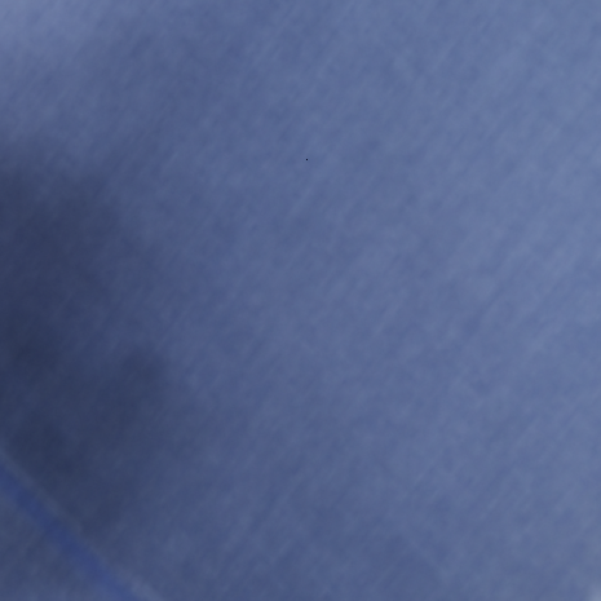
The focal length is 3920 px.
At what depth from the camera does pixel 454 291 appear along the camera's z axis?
719 millimetres

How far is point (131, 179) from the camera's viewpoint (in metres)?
0.753

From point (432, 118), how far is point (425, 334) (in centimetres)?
4.0

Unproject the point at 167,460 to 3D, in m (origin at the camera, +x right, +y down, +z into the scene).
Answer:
(-0.025, 0.030, 0.739)

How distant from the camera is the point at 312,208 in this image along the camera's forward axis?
0.735m

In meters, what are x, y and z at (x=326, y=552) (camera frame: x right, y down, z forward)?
(0.005, 0.046, 0.719)

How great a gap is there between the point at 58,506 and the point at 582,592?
0.109 meters

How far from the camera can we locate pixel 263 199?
740 mm

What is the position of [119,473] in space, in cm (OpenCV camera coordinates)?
(-3.4, 3.3, 74.4)

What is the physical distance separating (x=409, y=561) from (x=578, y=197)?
73mm

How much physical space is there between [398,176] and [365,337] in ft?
0.101

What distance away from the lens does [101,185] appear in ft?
2.479

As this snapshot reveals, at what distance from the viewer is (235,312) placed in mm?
738

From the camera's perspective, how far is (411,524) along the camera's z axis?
2.342 feet

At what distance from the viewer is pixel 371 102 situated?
73.3 cm

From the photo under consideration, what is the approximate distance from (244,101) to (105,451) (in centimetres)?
7.2

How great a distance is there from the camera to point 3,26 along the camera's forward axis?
2.529 feet
